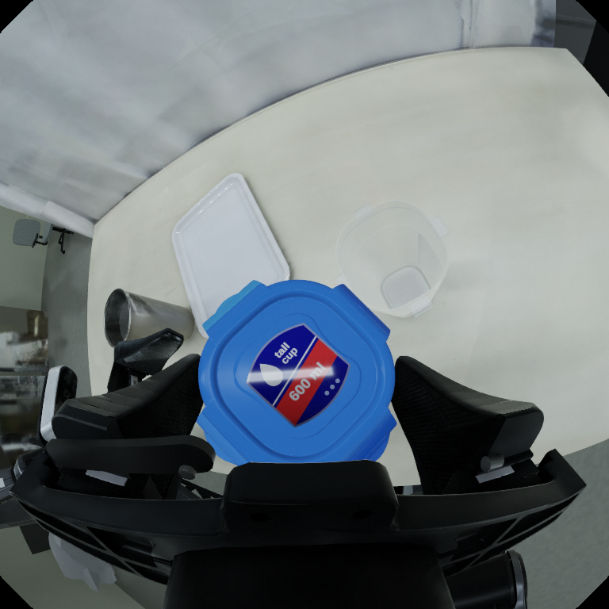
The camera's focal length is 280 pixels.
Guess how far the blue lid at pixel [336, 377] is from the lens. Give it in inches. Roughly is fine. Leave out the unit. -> 5
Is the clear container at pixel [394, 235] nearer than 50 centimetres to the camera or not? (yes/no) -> yes
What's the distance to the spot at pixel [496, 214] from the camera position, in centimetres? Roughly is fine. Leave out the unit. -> 29
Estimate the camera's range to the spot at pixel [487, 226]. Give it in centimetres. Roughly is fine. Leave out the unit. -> 30
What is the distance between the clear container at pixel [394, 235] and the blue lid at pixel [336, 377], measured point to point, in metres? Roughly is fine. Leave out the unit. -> 0.17
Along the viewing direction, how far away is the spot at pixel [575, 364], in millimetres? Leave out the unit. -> 228
